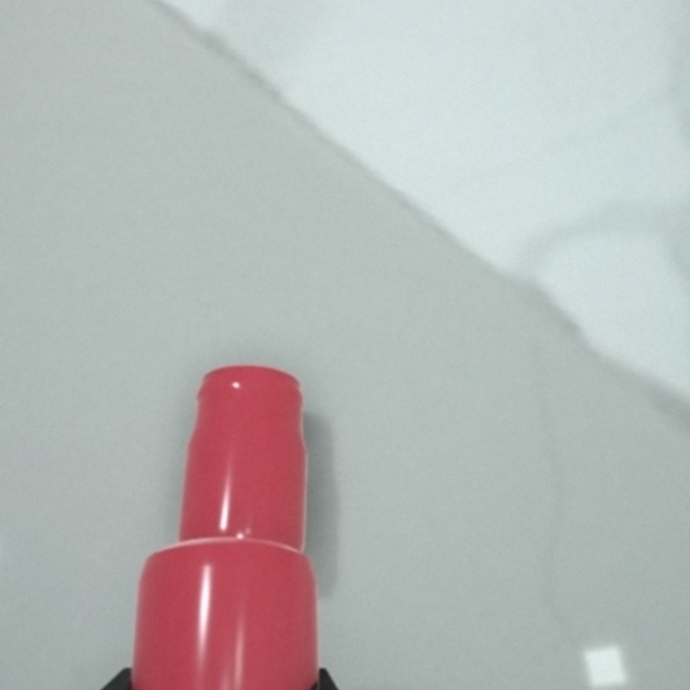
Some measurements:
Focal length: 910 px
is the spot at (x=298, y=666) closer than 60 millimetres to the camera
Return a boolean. false
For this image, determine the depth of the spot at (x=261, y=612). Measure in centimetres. 12.7
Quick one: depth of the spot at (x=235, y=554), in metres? 0.130
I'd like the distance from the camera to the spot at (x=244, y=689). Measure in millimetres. 122
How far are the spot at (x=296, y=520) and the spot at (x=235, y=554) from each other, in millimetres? 65
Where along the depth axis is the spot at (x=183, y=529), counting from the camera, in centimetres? 19.2
